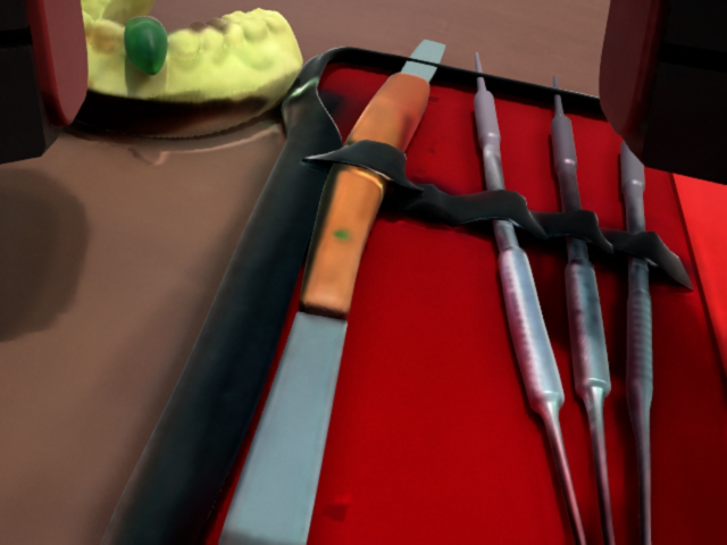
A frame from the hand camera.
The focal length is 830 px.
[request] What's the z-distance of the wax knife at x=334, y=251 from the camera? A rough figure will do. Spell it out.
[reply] sixteen centimetres
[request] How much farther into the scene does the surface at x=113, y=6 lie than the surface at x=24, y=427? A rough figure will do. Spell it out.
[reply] nine centimetres
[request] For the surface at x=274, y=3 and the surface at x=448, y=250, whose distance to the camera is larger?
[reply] the surface at x=274, y=3
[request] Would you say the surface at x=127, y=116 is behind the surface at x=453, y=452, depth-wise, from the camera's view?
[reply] yep
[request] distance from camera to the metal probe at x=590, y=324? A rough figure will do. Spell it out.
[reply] sixteen centimetres
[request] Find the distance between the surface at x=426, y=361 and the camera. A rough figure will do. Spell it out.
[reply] sixteen centimetres
